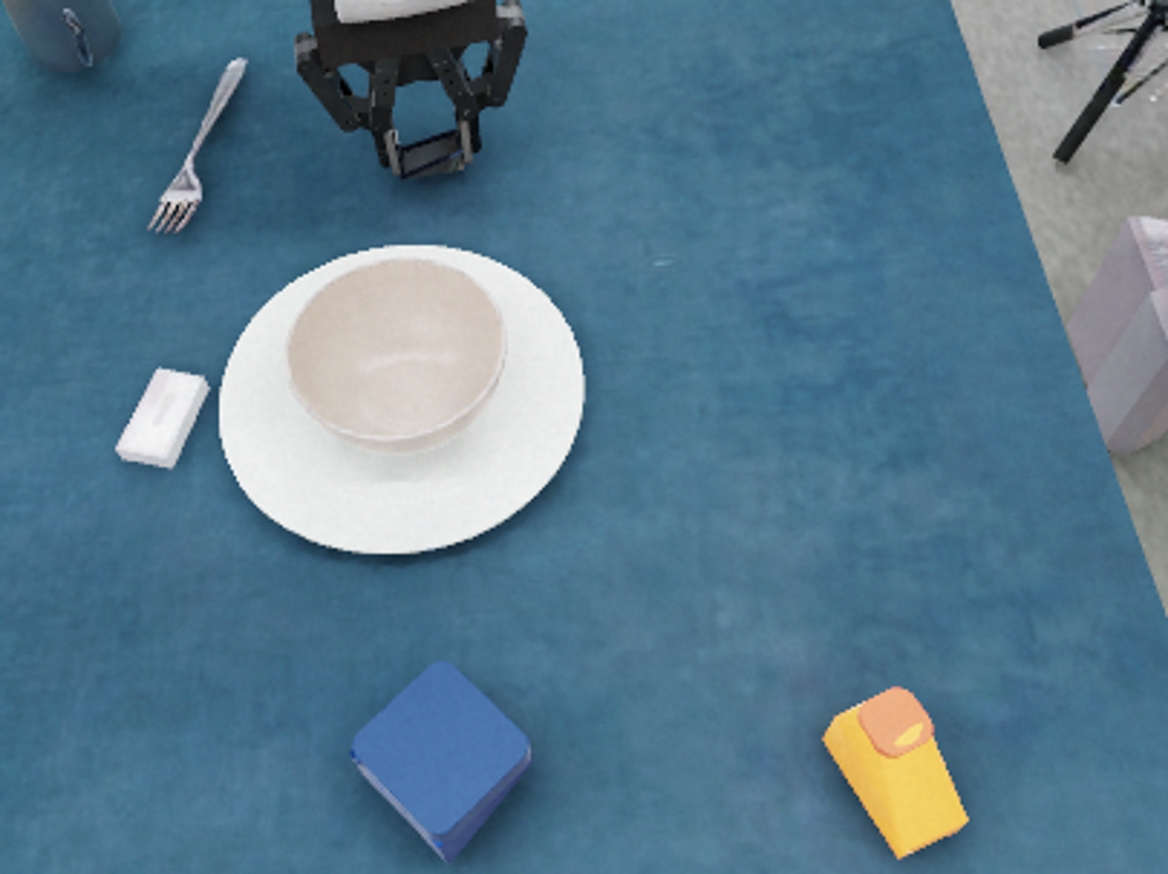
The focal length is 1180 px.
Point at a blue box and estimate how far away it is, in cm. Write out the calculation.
Position in the image: (474, 751)
Opposite edges: (389, 702), (495, 808)
Span in the image = sqrt((495 - 389)^2 + (808 - 702)^2) = 150 px
Physical span: about 7.3 cm
Distance = focal length * physical span / span in the image = 1180 * 7.3 / 150 = 57.4 cm
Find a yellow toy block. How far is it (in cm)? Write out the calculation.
Position in the image: (866, 745)
Opposite edges: (861, 704), (942, 839)
Span in the image = sqrt((942 - 861)^2 + (839 - 704)^2) = 157 px
Physical span: about 7.2 cm
Distance = focal length * physical span / span in the image = 1180 * 7.2 / 157 = 54.1 cm
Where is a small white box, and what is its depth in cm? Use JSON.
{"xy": [151, 425], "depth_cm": 67.6}
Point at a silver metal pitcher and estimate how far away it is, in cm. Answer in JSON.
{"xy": [59, 36], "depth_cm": 81.3}
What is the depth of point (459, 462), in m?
0.657
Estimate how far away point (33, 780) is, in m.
0.591
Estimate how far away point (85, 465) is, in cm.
67.9
